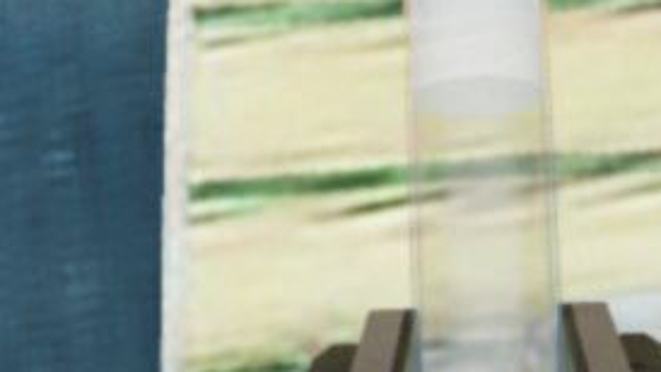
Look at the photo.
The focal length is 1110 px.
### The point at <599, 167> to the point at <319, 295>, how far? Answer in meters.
0.050m.

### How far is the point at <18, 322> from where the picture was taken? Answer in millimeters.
261mm.

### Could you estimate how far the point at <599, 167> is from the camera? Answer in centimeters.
17.8cm.

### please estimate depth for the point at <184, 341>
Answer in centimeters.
18.2cm.

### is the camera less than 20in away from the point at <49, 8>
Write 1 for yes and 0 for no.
1

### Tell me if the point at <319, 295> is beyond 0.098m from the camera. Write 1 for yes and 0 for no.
1

